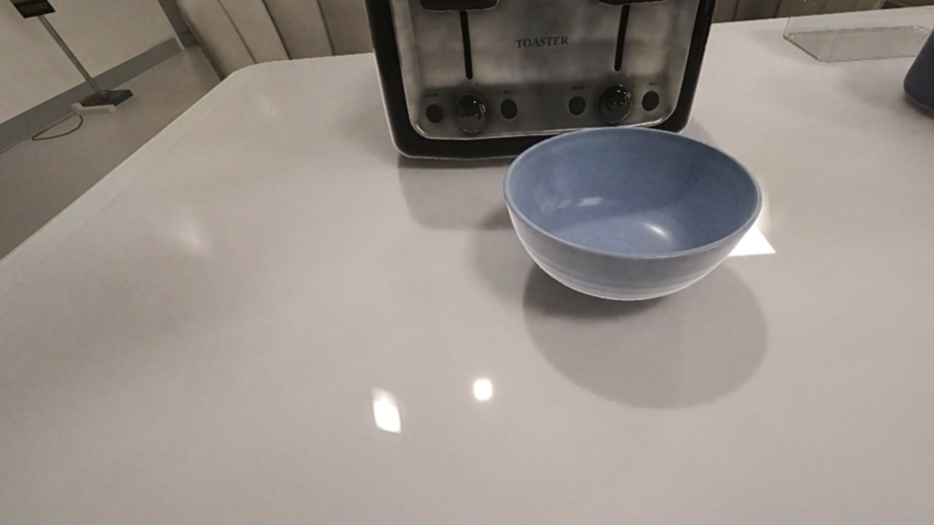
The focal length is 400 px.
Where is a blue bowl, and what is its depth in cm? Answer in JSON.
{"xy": [687, 218], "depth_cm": 25.2}
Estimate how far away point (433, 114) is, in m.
0.315
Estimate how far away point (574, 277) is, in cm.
19.5
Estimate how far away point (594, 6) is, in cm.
27.5
